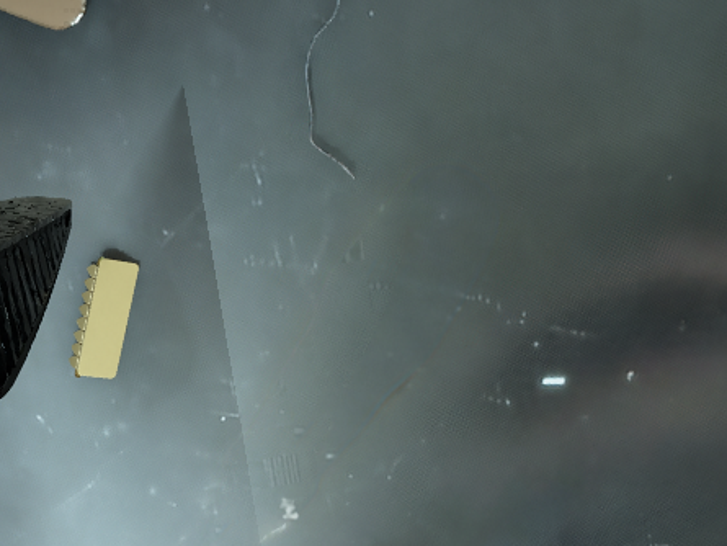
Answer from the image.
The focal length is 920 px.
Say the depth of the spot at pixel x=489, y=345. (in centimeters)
Its depth is about 27.1 cm.

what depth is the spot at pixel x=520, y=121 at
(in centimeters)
Estimated at 25.8 cm.

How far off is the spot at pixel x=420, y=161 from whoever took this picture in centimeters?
Around 25.7 cm.

